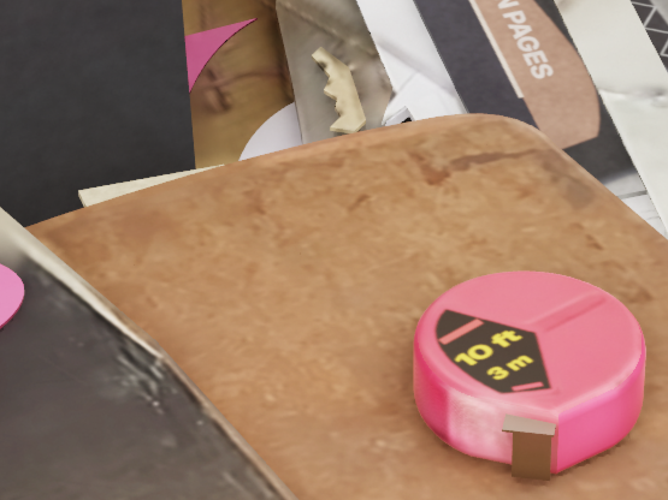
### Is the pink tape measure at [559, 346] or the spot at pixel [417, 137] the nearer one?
The pink tape measure at [559, 346]

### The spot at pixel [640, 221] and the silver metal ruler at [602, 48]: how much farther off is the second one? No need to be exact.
Roughly 16cm

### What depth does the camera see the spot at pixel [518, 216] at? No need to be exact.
Roughly 72cm

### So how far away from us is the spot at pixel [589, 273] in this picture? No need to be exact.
Roughly 70cm

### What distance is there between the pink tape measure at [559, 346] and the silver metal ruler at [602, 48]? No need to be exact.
Roughly 25cm

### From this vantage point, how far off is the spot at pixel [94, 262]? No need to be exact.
Roughly 71cm

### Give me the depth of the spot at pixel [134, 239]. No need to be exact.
Roughly 72cm

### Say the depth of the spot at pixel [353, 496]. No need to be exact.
Roughly 63cm

